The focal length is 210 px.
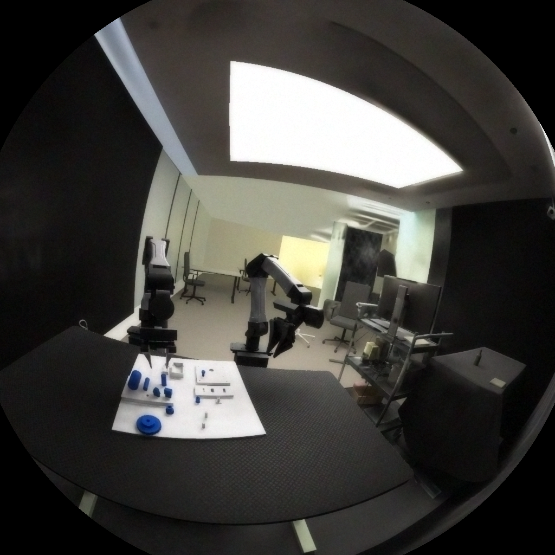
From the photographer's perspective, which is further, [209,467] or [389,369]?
[389,369]

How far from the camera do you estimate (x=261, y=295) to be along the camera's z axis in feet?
2.939

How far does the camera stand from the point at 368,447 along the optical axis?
0.395 m

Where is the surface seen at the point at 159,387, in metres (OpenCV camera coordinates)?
(-0.344, 0.319, 0.485)

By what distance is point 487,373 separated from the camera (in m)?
0.792

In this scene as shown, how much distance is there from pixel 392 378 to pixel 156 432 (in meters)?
1.523

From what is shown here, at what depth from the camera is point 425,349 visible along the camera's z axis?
1.130m

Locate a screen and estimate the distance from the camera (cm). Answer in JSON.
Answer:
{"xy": [399, 301], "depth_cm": 128.3}

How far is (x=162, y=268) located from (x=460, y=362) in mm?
1805

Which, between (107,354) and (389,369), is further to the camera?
(389,369)

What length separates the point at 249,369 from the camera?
2.483ft

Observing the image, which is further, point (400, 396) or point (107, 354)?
point (400, 396)

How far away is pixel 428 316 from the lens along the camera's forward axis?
41.96 inches

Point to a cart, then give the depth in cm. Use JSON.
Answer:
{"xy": [377, 378], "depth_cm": 139.4}

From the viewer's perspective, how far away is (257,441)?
0.403 metres

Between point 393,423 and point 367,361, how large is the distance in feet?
2.058

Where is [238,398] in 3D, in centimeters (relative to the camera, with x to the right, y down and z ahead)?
(-11.8, 36.8, 55.7)

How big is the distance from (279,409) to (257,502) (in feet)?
1.060

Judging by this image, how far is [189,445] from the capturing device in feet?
1.115
